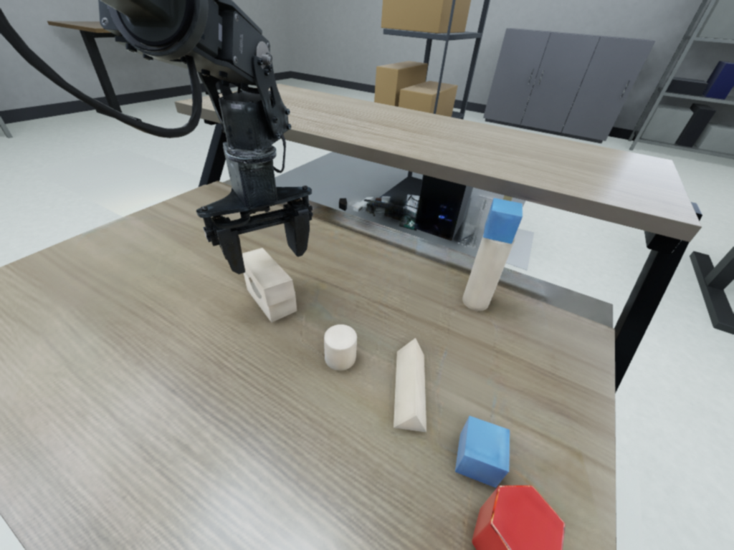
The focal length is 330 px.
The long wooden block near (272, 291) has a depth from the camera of 313 millimetres.
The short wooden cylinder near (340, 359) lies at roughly 289 millimetres from the camera.
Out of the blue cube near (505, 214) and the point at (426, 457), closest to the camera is the point at (426, 457).
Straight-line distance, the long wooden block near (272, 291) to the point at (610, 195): 329 millimetres.
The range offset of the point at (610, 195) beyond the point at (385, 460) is 66 millimetres.
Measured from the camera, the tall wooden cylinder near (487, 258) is 329 millimetres away.
